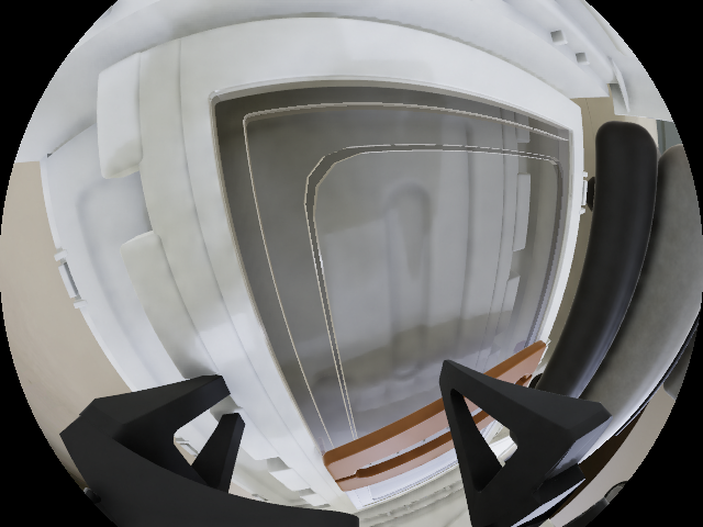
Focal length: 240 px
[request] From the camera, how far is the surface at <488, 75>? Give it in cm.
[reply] About 6.7 cm from the camera.
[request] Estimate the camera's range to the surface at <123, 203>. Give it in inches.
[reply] Depth: 2.8 in.
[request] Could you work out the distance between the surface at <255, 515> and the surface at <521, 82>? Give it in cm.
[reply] Estimated: 16.6 cm.
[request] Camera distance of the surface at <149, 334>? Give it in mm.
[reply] Roughly 96 mm.
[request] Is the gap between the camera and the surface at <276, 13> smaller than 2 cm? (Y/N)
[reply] N
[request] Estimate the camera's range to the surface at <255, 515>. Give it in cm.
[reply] Around 2.0 cm.
